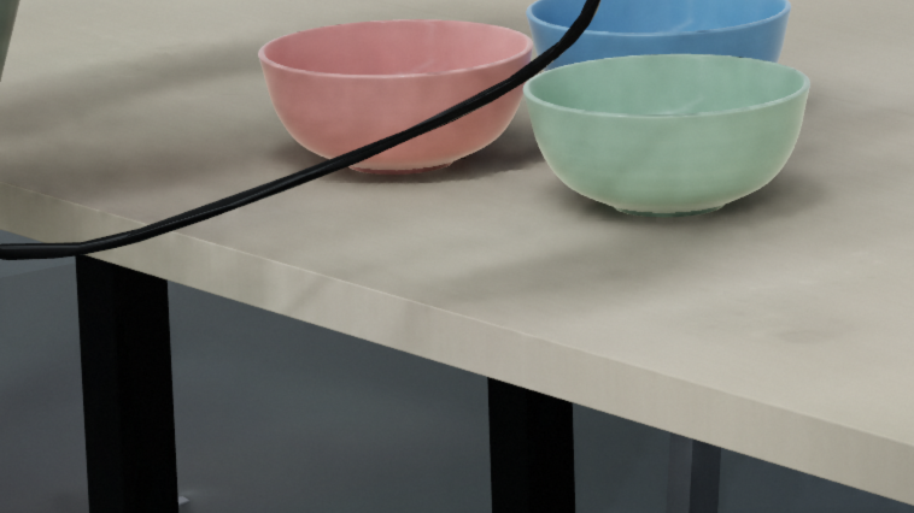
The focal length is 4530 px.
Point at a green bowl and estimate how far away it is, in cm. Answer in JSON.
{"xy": [699, 134], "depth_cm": 203.6}
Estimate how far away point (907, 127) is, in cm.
225.1
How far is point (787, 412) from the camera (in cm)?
178.0
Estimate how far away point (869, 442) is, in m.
1.75
